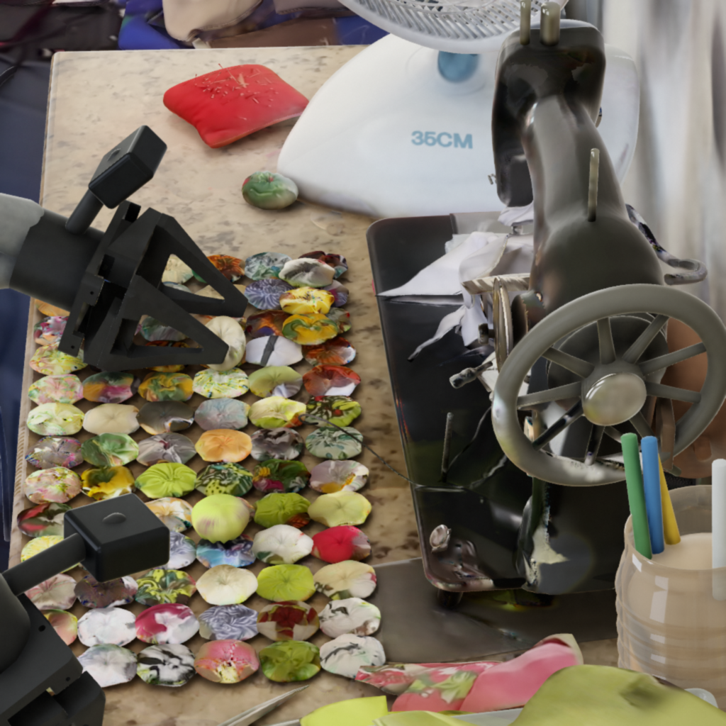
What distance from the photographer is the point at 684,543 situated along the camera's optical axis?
141.4 cm

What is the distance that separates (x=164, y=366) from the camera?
1.872 meters

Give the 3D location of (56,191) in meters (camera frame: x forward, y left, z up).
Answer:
(2.073, 0.221, 0.124)

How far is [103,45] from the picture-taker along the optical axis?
2.502 metres

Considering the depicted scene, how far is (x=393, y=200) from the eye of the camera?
6.637 feet

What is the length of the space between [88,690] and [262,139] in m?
0.773

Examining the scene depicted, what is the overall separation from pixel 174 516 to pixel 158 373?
157 mm

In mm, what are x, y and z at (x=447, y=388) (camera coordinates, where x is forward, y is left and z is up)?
(1747, -51, -15)

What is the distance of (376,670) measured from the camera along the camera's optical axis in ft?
5.270

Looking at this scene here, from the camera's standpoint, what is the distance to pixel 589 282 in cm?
152.9

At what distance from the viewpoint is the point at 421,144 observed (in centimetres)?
204.7

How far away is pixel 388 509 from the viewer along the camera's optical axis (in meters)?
1.753

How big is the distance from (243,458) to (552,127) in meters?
0.292

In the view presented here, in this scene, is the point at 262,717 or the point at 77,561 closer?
the point at 77,561

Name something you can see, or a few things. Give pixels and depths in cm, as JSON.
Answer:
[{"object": "silver scissors", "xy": [237, 719], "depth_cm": 158.5}, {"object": "red pincushion", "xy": [218, 96], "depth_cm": 213.2}, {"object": "green stick", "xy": [642, 520], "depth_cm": 139.6}, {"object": "multicoloured fabric yo-yo patchwork", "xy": [332, 388], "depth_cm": 184.9}]

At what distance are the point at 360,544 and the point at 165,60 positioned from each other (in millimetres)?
646

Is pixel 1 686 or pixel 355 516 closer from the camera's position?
pixel 1 686

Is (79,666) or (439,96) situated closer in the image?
(79,666)
